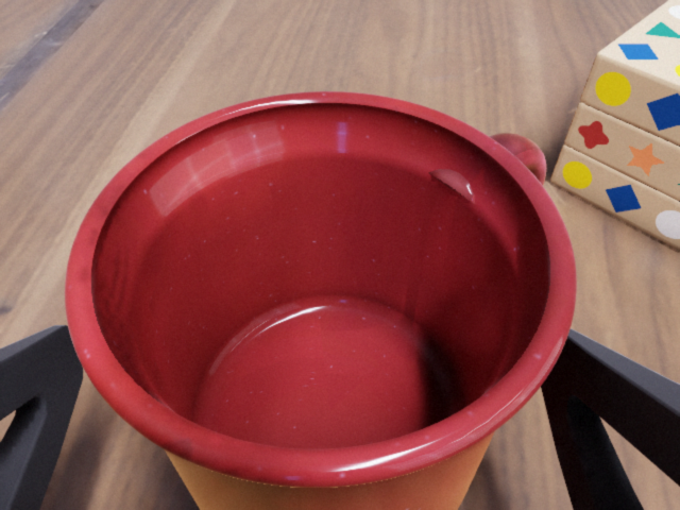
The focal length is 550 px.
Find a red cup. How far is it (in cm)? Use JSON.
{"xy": [294, 368], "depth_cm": 16.4}
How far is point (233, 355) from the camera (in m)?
0.166
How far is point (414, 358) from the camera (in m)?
0.166
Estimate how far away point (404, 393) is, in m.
0.158
